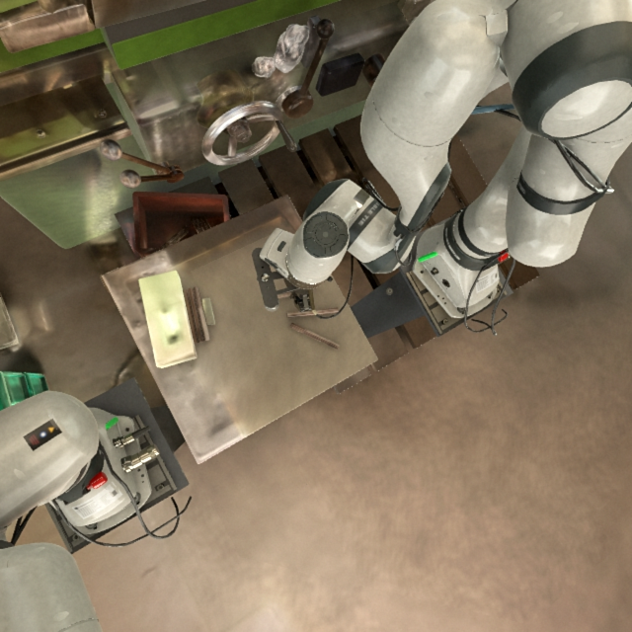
What is the depth value of the handwheel at pixel 238,133?
Answer:
0.97 meters
Please compare the crumpled silvery wrapping at pixel 289,50 and the control lever at pixel 297,99 and say which is nearer to the camera.
Answer:
the crumpled silvery wrapping
How far off is the reddish-brown crate at pixel 161,221 from whoever took this picture?
Answer:
1.56 meters
How much distance lies between the control lever at pixel 297,99 and the pale green block at pixel 163,295, point to point?
Answer:
0.58 meters
Could you estimate how much farther the spot at 304,516 is from the camera than the pale green block at pixel 163,295?
Answer:
0.71 meters
